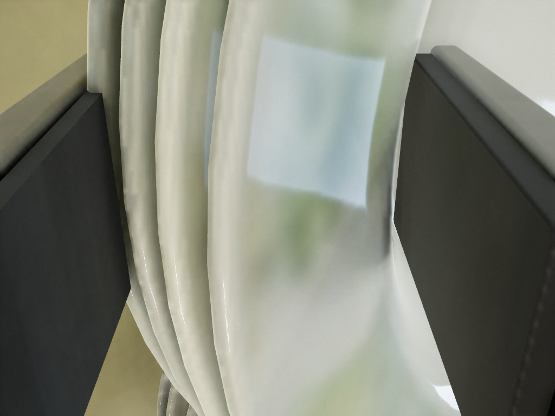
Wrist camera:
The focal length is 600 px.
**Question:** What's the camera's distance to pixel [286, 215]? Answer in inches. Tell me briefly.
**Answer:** The camera depth at pixel [286, 215] is 2.4 in.

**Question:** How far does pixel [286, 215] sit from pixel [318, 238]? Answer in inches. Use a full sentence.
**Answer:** The actual distance between pixel [318, 238] and pixel [286, 215] is close to 0.3 in.

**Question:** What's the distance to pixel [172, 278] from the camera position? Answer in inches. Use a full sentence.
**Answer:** From where the picture was taken, pixel [172, 278] is about 2.5 in away.

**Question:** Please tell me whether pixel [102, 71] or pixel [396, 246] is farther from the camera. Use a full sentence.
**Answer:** Between pixel [102, 71] and pixel [396, 246], the object deeper in the scene is pixel [396, 246].

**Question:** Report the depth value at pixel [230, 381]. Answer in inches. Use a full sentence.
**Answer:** From the viewpoint of this photo, pixel [230, 381] is 2.5 in away.

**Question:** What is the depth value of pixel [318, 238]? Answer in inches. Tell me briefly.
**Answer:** The camera sees pixel [318, 238] at a depth of 2.6 in.

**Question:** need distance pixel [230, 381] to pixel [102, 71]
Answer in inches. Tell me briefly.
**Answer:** The distance from pixel [230, 381] to pixel [102, 71] is 1.5 in.

